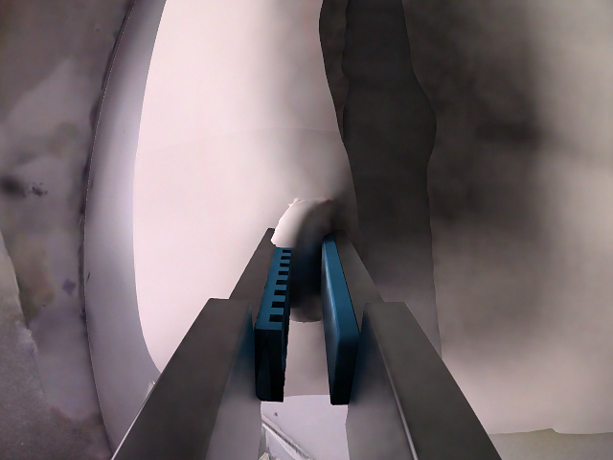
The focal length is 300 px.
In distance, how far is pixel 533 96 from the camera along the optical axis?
194mm

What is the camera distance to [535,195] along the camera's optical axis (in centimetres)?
20.0

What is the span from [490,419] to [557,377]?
0.256ft

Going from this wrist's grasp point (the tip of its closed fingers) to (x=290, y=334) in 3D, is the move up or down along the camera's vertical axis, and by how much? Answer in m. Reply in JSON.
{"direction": "down", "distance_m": 0.024}

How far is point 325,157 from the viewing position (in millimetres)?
88

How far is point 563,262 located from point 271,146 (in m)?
0.254

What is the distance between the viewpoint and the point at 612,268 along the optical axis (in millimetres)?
160

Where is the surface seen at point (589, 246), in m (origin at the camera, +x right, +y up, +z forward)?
(0.239, -0.014, 0.174)

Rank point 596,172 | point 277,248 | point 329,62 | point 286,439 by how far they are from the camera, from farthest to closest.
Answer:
point 286,439, point 329,62, point 596,172, point 277,248

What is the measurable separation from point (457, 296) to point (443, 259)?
1.42 inches

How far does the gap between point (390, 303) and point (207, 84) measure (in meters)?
0.099

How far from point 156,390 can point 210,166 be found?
86 millimetres

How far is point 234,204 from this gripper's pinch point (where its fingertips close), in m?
0.028

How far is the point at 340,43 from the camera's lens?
29.4cm

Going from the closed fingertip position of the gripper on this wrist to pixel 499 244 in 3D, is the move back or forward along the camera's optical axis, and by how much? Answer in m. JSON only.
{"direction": "forward", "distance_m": 0.130}

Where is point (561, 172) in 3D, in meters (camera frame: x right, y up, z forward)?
(0.215, 0.048, 0.186)

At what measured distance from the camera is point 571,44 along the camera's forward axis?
0.535 ft

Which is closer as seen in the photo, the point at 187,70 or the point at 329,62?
the point at 187,70

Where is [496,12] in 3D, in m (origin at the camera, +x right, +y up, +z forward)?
(0.186, 0.213, 0.198)

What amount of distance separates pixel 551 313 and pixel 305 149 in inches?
10.07

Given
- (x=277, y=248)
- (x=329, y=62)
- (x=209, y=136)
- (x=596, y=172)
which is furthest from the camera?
(x=329, y=62)

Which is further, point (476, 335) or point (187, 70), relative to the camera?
point (476, 335)

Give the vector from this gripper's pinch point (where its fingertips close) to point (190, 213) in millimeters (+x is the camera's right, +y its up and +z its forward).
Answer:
(-41, 14, 14)

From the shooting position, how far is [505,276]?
0.216 m

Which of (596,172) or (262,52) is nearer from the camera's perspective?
(262,52)

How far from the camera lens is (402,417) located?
0.020 m

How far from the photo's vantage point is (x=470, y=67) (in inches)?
8.70
